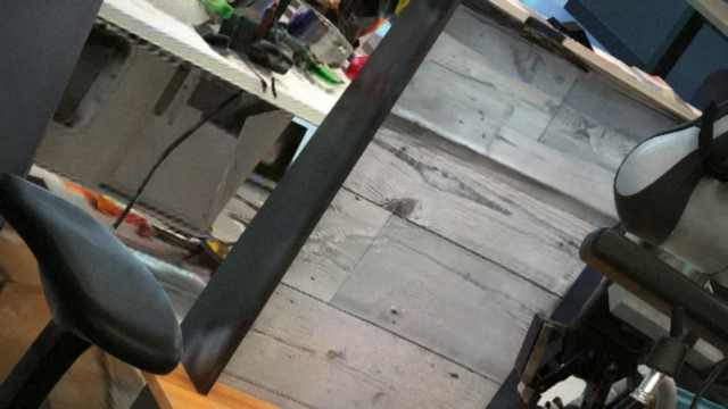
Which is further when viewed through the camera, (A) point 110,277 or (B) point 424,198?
(B) point 424,198

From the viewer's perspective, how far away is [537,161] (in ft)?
7.53

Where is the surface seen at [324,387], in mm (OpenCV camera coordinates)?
(-39, 183, 2335)

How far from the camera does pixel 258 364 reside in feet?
7.51

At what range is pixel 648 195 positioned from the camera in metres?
2.02

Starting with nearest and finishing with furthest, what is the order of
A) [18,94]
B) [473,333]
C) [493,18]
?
[18,94] → [493,18] → [473,333]

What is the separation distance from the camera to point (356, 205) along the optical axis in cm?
224.8

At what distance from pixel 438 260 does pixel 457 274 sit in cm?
2.9

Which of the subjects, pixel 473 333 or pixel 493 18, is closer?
pixel 493 18

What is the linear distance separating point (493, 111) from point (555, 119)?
7.1 centimetres

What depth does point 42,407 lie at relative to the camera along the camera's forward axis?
3.47 m

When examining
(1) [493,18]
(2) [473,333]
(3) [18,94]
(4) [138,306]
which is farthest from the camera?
(2) [473,333]

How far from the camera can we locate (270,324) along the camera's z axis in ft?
7.46

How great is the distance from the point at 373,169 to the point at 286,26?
148.9 cm

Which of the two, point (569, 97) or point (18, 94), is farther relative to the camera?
point (569, 97)

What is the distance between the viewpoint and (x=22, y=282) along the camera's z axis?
10.973ft

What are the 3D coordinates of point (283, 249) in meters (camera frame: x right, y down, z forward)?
(-0.075, 0.042, 2.199)

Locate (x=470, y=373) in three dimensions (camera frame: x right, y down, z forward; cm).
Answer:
(10.9, 17.3, 239.6)

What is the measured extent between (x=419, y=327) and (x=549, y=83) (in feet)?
0.94

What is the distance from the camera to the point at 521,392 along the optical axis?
2203mm

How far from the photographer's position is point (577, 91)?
89.46 inches

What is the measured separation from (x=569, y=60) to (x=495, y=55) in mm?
70

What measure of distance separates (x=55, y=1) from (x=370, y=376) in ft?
2.16
